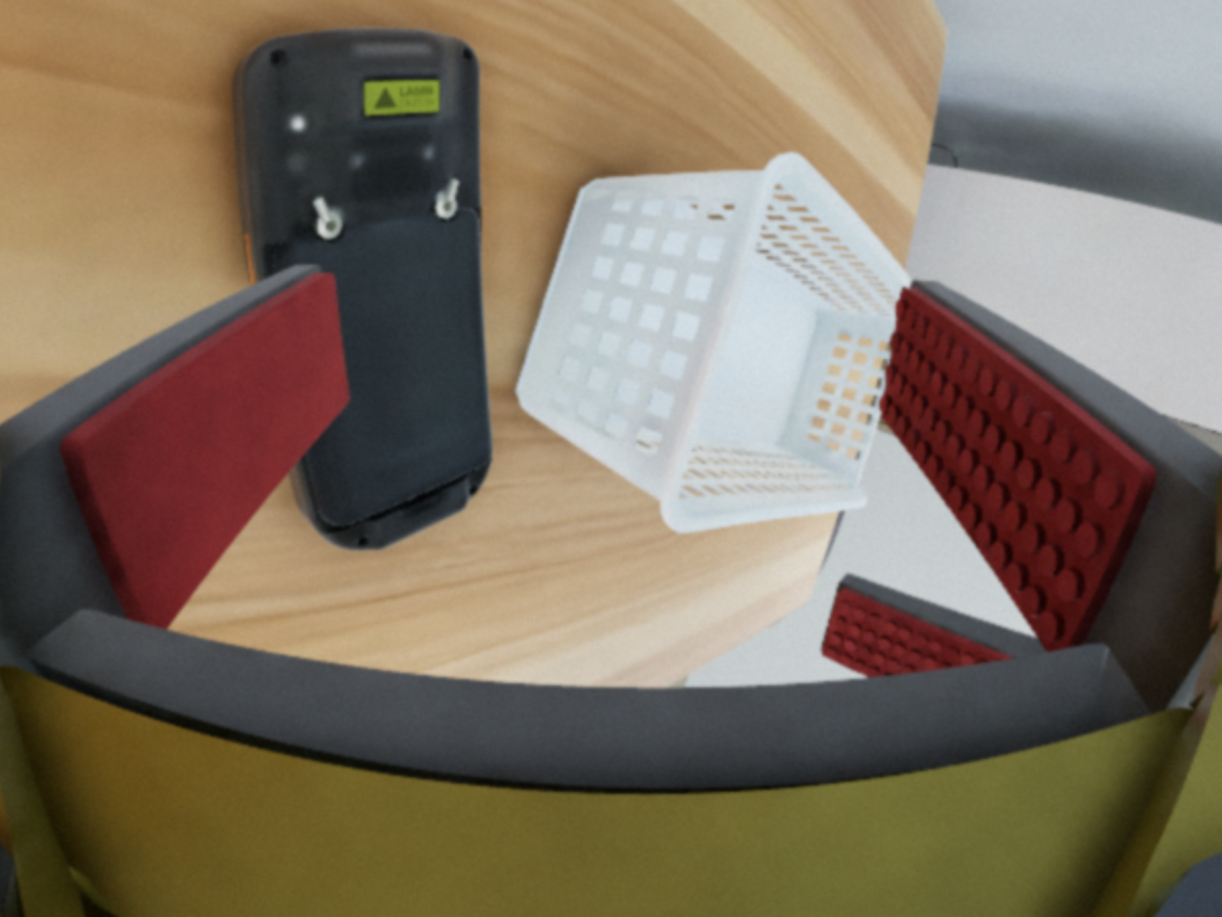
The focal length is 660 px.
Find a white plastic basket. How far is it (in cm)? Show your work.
Position in the image: (642, 300)
Edges: (674, 529), (747, 170)
Apparent size = √((747 - 674)² + (529 - 170)²) = 366 px
True size ≈ 11.3 cm
Depth = focal length × true size / apparent size = 660 × 11.3 / 366 = 20.4 cm
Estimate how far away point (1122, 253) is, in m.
0.536
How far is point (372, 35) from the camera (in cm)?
14.0
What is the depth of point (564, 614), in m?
0.313
